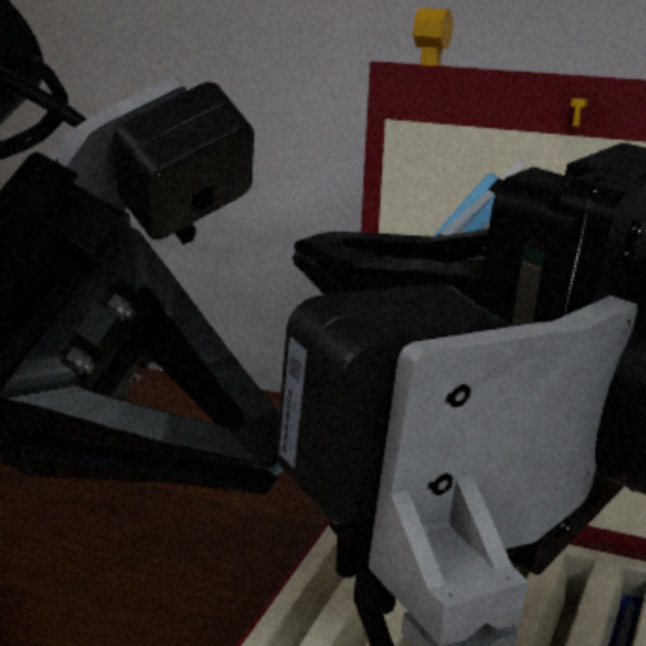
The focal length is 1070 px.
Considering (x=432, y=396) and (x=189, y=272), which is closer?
(x=432, y=396)

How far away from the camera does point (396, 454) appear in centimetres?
20.3

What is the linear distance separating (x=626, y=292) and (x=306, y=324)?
8.4 cm

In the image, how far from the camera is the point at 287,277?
31.82 inches

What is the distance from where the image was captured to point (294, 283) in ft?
2.649

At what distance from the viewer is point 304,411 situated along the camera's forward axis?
213mm

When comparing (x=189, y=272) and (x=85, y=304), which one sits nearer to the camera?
(x=85, y=304)

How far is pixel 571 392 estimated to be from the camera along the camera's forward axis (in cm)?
22.2

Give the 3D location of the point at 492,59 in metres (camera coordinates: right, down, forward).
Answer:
(0.107, -0.166, 0.679)

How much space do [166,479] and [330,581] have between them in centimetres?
23.1

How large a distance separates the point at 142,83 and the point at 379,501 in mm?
633

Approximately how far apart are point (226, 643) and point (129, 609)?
0.067 m

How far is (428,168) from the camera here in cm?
53.1

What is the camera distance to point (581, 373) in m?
0.223

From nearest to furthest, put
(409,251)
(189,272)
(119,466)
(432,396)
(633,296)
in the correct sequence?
1. (432,396)
2. (633,296)
3. (409,251)
4. (119,466)
5. (189,272)

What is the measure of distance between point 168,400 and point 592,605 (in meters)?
0.435

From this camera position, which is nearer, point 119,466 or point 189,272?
point 119,466

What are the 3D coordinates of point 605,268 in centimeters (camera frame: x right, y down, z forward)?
(6.2, -1.2, 23.4)

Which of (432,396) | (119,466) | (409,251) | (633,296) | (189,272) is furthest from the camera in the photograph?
(189,272)

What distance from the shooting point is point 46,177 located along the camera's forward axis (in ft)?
1.020

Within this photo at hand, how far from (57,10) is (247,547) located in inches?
16.36

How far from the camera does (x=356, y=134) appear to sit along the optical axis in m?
0.738

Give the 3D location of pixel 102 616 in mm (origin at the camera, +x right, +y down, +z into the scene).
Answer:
(-127, 170, 617)
